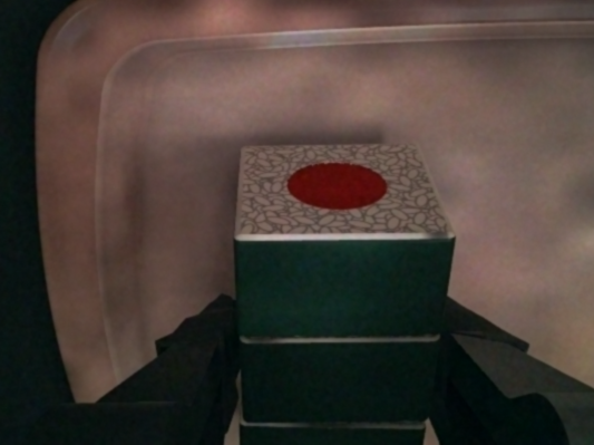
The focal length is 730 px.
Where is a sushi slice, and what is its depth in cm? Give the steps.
Location: (357, 242)
Opposite edges: (233, 240), (455, 240)
Span in pixels = 455 - 233 = 222 px
Real span ≈ 3.7 cm
Distance = focal length · real span / span in pixels = 730 · 3.7 / 222 = 12.2 cm
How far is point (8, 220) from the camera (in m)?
0.176
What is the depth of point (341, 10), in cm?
13.7
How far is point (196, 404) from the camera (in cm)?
11.9
